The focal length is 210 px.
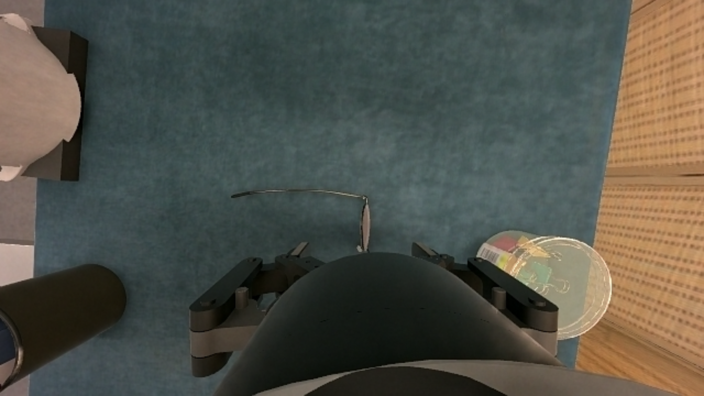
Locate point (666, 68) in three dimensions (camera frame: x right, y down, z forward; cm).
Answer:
(86.9, -35.8, 58.7)

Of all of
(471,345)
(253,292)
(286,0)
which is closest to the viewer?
(471,345)

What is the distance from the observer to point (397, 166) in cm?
25.9

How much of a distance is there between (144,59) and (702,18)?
3.886 ft

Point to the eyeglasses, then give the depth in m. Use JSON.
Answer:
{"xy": [364, 228], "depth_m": 0.221}

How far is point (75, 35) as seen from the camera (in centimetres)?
24.3

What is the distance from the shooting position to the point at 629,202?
66.9cm

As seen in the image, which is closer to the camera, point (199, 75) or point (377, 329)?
point (377, 329)

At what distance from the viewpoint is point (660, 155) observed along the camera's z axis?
1.963 ft

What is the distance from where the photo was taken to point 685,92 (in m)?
0.552

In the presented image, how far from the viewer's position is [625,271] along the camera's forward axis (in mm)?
690

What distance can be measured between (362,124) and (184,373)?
0.388 meters

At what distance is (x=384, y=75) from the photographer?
0.255m

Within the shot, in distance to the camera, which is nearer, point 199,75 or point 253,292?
point 253,292

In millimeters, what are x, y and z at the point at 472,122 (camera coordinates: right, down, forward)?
(146, -91, 257)

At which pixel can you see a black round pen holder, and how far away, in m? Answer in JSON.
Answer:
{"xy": [40, 339], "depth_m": 0.193}

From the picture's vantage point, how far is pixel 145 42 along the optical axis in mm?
255

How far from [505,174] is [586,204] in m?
0.107

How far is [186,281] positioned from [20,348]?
117 millimetres
